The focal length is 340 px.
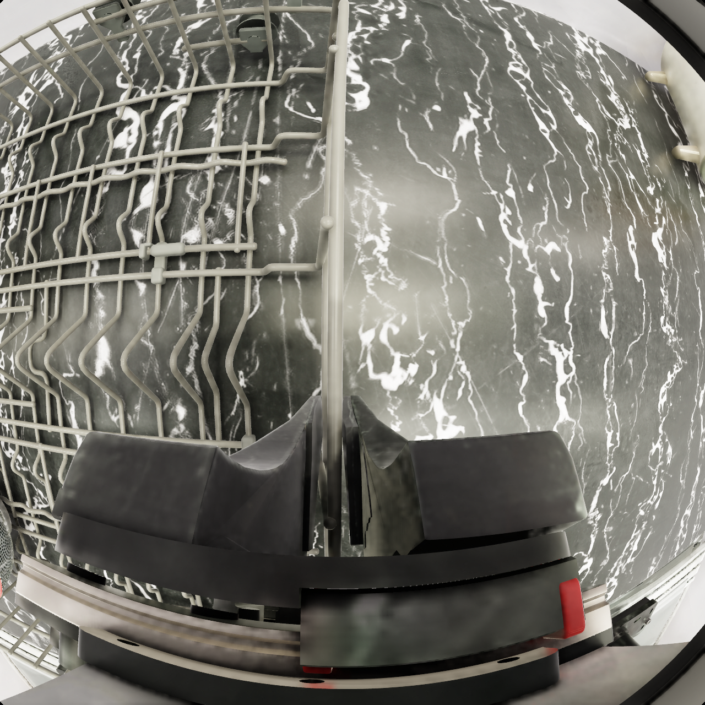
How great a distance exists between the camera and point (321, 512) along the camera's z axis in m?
0.206

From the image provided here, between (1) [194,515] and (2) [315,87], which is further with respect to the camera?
(2) [315,87]

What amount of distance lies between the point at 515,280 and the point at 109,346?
27.6cm

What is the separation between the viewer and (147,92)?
0.575ft

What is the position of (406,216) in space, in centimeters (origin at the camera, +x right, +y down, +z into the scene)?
(3.4, -8.6, 20.2)

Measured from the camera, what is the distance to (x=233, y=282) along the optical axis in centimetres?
19.3

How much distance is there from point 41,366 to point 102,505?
0.819 feet

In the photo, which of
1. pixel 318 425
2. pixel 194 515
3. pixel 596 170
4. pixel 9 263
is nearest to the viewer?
pixel 194 515

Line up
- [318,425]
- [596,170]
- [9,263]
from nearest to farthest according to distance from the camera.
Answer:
[318,425]
[9,263]
[596,170]

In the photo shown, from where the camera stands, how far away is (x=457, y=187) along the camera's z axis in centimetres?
20.5

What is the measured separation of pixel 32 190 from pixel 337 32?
0.859 ft

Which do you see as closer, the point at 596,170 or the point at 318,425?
the point at 318,425

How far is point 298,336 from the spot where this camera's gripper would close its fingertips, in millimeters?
65

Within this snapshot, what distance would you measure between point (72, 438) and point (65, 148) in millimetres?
227

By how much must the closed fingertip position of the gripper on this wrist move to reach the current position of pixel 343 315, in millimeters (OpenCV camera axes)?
(1, -37, 57)

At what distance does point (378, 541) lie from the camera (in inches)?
2.53

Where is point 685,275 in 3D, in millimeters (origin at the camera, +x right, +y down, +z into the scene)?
(364, -84, 239)

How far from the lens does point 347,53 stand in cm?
19.1

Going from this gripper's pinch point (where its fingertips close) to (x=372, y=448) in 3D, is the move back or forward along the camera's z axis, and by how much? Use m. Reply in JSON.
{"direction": "back", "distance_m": 0.057}

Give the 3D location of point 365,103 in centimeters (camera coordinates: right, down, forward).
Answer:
(0.9, -17.4, 19.5)

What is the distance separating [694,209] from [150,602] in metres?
0.535

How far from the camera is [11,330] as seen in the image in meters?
0.172

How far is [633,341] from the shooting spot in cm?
23.0

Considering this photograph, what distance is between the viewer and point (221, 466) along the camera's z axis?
0.037 m

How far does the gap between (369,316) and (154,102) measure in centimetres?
22.6

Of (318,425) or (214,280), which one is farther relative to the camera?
(214,280)

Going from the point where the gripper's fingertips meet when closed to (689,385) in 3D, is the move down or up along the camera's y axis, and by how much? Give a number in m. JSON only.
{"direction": "down", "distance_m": 0.022}
